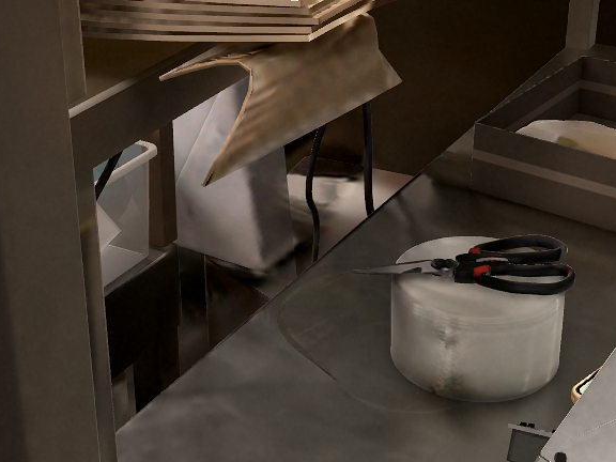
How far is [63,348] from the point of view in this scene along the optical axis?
419mm

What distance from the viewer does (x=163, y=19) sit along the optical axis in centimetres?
42.7

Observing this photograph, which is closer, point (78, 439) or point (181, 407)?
point (78, 439)

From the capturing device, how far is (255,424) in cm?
102.3

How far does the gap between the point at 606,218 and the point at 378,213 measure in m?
0.246

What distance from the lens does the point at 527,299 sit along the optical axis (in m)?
1.036

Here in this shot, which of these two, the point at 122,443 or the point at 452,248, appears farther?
the point at 452,248

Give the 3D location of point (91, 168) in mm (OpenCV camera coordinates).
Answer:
(-77, -22, 437)

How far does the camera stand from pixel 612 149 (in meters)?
1.352

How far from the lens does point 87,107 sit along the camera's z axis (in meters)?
0.427

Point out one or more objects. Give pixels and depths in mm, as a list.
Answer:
- round whitish container (470, 309): 1022 mm

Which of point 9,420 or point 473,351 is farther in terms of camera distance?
point 473,351

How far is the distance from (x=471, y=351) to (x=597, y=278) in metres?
0.269

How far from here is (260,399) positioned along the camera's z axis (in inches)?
41.53

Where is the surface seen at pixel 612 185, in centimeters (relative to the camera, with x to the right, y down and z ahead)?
(32.1, -4.8, 131.3)

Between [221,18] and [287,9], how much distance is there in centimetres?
2.6

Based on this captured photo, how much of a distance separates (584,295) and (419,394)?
0.241 meters

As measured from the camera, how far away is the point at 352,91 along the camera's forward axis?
0.481 meters
